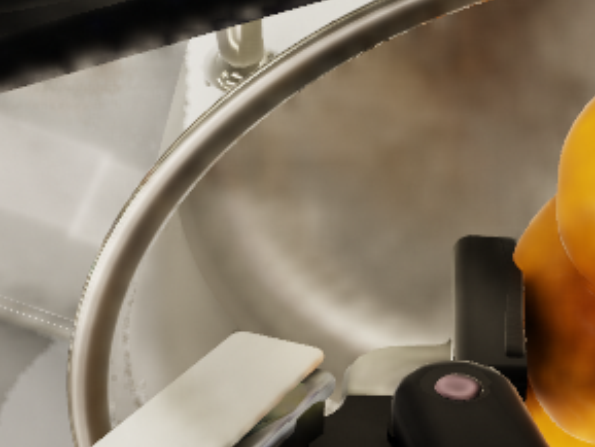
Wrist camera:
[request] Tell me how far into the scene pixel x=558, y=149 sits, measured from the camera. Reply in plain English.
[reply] Maybe 200mm.
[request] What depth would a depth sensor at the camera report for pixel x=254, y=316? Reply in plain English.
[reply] The depth is 211mm.
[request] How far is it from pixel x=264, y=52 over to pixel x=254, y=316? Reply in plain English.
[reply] Best guess: 84mm.
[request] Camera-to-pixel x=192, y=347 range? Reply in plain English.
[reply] 189mm or so.
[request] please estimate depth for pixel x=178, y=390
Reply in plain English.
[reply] Depth: 116mm.
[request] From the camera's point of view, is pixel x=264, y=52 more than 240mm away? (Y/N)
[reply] N.
